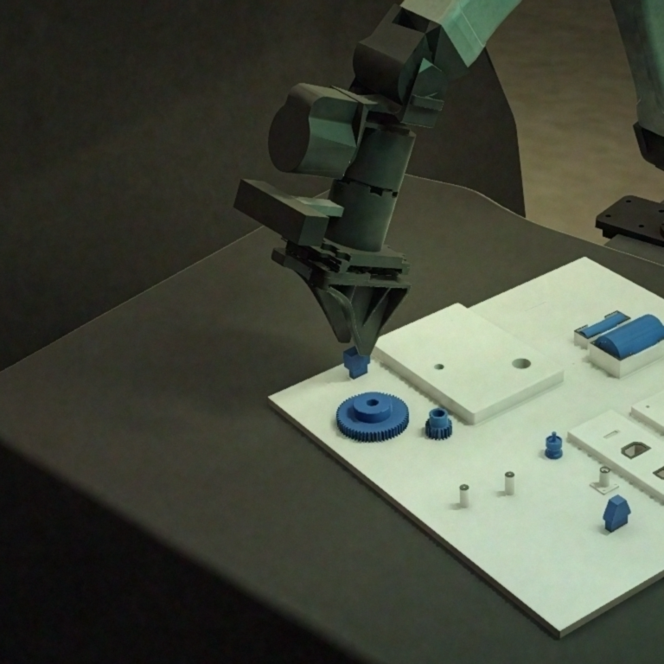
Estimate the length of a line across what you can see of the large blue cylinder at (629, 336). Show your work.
Actual size ~ 3.0 cm
Opposite edges: (624, 324), (638, 353)
Size in pixels = sqrt((638 - 624)**2 + (353 - 324)**2) = 32 px
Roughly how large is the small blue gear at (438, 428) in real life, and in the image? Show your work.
Actual size ~ 2.7 cm
Opposite edges: (438, 408), (438, 440)
Size in pixels = 440 - 408 = 32 px
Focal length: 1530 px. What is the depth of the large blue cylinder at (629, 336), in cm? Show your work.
Distance = focal length * actual size / size in pixels = 1530 * 3.0 / 32 = 143.4 cm
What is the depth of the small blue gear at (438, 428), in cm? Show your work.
Distance = focal length * actual size / size in pixels = 1530 * 2.7 / 32 = 129.1 cm
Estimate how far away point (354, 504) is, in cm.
124.2
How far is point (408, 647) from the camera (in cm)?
109.3
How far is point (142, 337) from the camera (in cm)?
147.5
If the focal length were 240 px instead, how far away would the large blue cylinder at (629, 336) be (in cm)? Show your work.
Distance = focal length * actual size / size in pixels = 240 * 3.0 / 32 = 22.5 cm
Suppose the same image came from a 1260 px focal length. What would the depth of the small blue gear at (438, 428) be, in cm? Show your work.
Distance = focal length * actual size / size in pixels = 1260 * 2.7 / 32 = 106.3 cm
